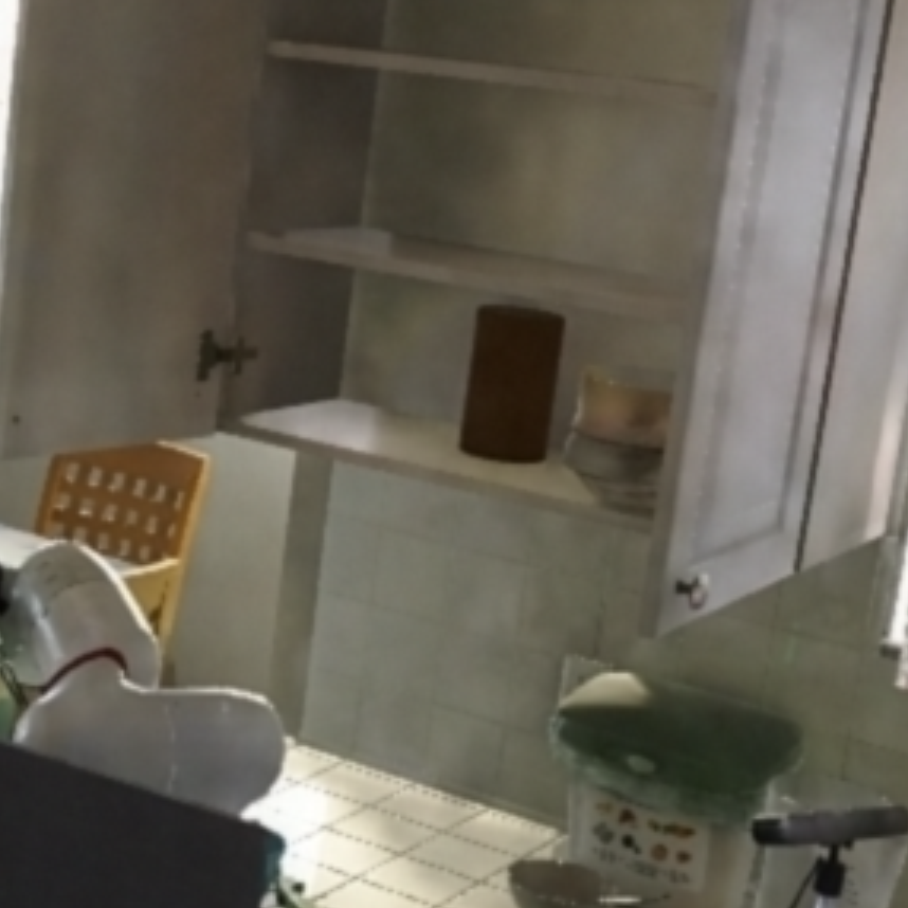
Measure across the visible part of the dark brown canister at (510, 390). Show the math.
Actual size ≈ 19.1 cm
Edges: (500, 462), (522, 308)
Size in the image = √((522 - 500)² + (462 - 308)²) = 156 px
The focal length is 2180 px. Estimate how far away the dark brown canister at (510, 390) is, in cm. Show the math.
Distance = focal length · actual size / size in the image = 2180 · 19.1 / 156 = 266.9 cm
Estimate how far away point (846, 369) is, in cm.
234.5
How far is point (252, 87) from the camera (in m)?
2.680
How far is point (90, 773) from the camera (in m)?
1.637
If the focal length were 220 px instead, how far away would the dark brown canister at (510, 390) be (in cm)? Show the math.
Distance = focal length · actual size / size in the image = 220 · 19.1 / 156 = 26.9 cm
